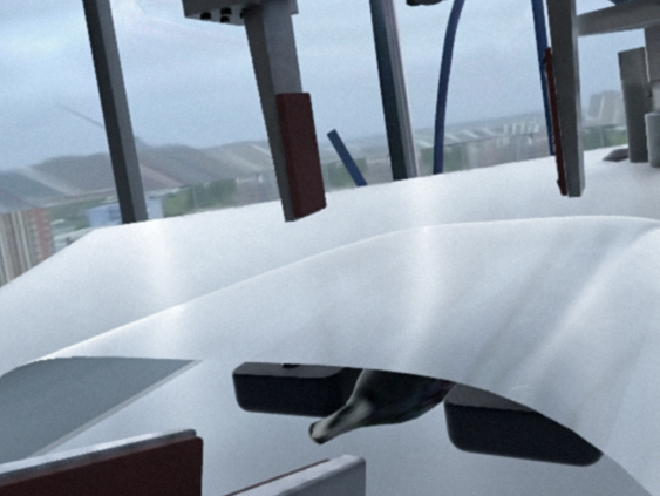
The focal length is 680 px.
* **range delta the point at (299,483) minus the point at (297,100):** -14.6 cm
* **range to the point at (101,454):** 10.6 cm
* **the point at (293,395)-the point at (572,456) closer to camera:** The point at (572,456)
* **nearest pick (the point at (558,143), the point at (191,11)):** The point at (558,143)
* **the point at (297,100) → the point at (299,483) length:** 16.7 cm
